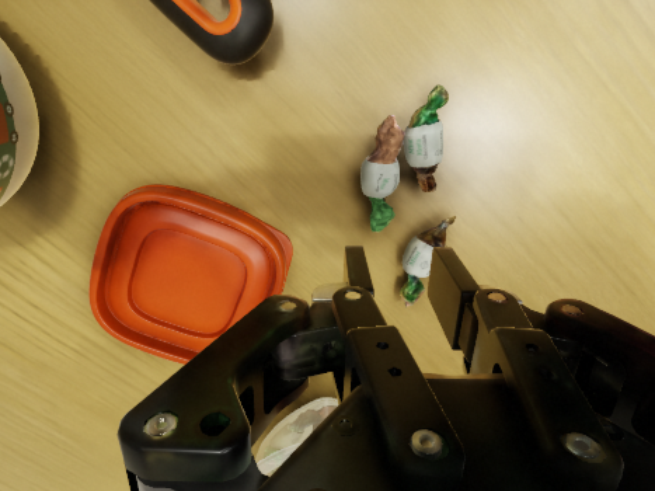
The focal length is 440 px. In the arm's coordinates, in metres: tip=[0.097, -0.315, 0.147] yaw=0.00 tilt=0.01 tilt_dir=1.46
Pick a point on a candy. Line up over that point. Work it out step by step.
Candy: at (376, 174)
Going straight down, the gripper lands at: (368, 198)
Offset right in the image ≈ 0.002 m
Offset up in the image ≈ 0.018 m
Image right, in the arm's axes = (cos(yaw), sin(yaw)) = (cos(0.00), sin(0.00)) = (1.000, 0.000)
Image up, in the arm's axes = (-sin(yaw), cos(yaw)) = (0.000, 1.000)
Move = offset right * image right + offset up * image up = 0.002 * (1.000, 0.000) + 0.018 * (0.000, 1.000) = (0.002, 0.018) m
Target = tip + move = (0.097, -0.315) + (0.002, 0.018) = (0.099, -0.297) m
Distance to move = sqrt(0.002^2 + 0.018^2) = 0.018 m
Lined up already (within 0.02 m)? 0.018 < 0.02, so yes
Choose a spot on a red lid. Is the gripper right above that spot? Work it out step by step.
Red lid: at (202, 285)
Going straight down, the gripper lands at: (368, 198)
Offset right in the image ≈ -0.100 m
Offset up in the image ≈ -0.056 m
Image right, in the arm's axes = (cos(yaw), sin(yaw)) = (cos(0.00), sin(0.00)) = (1.000, 0.000)
Image up, in the arm's axes = (-sin(yaw), cos(yaw)) = (0.000, 1.000)
Move = offset right * image right + offset up * image up = -0.100 * (1.000, 0.000) + (-0.056) * (0.000, 1.000) = (-0.100, -0.056) m
Target = tip + move = (0.097, -0.315) + (-0.100, -0.056) = (-0.003, -0.371) m
Distance to move = sqrt((-0.100)^2 + (-0.056)^2) = 0.115 m
Lined up (within 0.02 m)? 0.115 >= 0.02, so no
